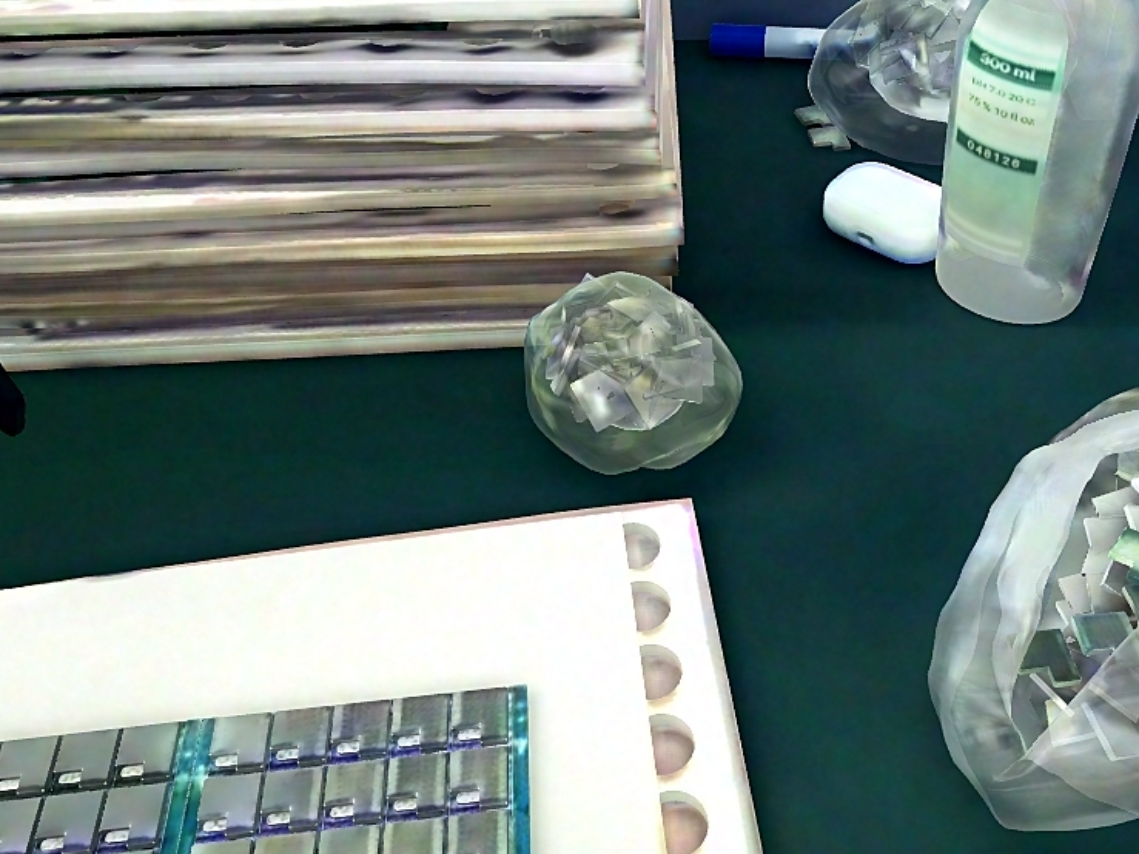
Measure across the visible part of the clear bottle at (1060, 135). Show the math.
Actual size ≈ 7.3 cm
Edge pixels: (947, 124), (1129, 143)
Size in pixels = √((1129 - 947)² + (143 - 124)²) = 183 px
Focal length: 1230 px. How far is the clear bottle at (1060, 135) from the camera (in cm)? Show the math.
Distance = focal length · actual size / size in pixels = 1230 · 7.3 / 183 = 49.1 cm
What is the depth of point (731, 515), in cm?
48.4
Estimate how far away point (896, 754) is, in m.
0.41
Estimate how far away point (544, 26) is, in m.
0.49
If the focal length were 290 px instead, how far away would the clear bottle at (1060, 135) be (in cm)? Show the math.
Distance = focal length · actual size / size in pixels = 290 · 7.3 / 183 = 11.6 cm
